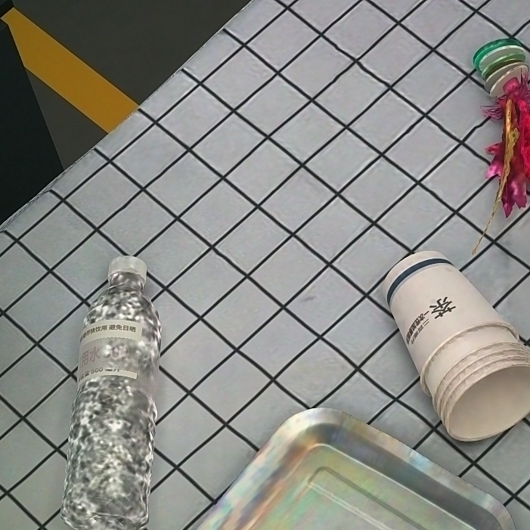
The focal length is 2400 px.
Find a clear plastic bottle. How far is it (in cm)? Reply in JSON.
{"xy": [119, 472], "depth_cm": 162.0}
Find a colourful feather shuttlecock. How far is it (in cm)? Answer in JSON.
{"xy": [519, 147], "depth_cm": 176.7}
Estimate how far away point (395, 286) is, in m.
1.680
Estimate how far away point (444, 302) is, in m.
1.650
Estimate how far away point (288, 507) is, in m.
1.649
